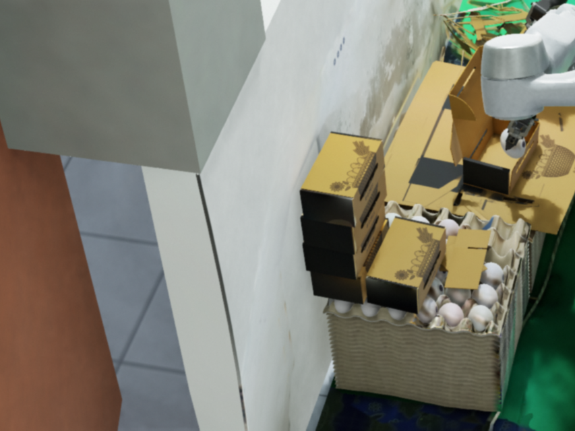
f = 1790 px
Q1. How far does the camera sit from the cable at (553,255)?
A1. The cable at (553,255) has a depth from the camera of 336 cm.

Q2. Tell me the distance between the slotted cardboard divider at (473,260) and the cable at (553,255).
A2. A straight line from the slotted cardboard divider at (473,260) to the cable at (553,255) would be 37 cm long.

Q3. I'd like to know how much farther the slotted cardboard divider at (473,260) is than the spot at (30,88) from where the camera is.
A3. With the spot at (30,88) set to zero depth, the slotted cardboard divider at (473,260) sits at 63 cm.

